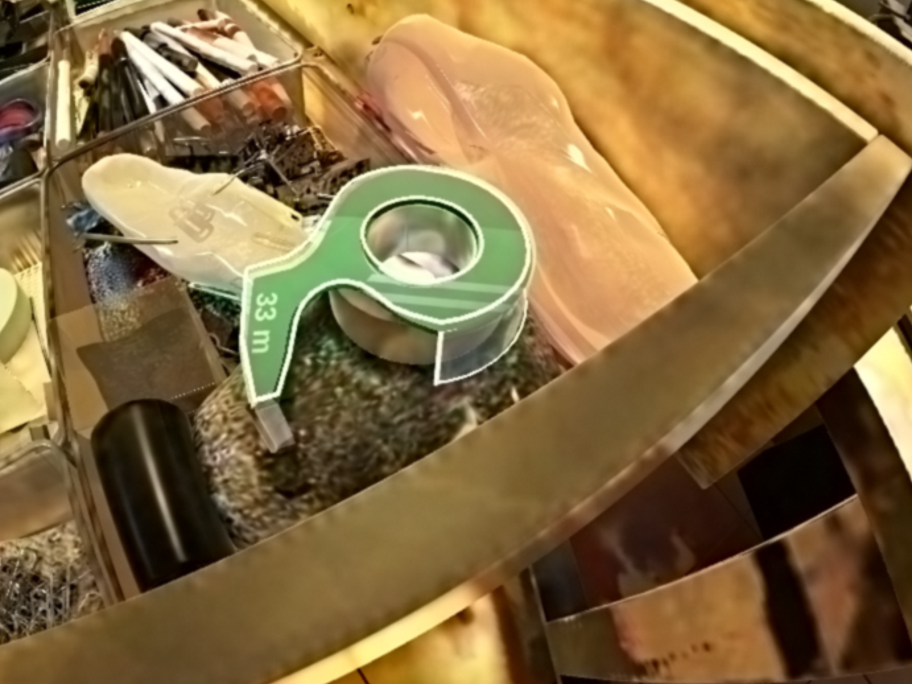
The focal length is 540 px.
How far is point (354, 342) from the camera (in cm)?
14.6
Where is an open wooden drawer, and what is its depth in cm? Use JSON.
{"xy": [771, 176], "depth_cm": 12.5}
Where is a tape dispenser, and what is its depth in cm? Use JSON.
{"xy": [488, 272], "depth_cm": 13.2}
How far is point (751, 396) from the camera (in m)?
0.17
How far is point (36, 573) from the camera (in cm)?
11.4
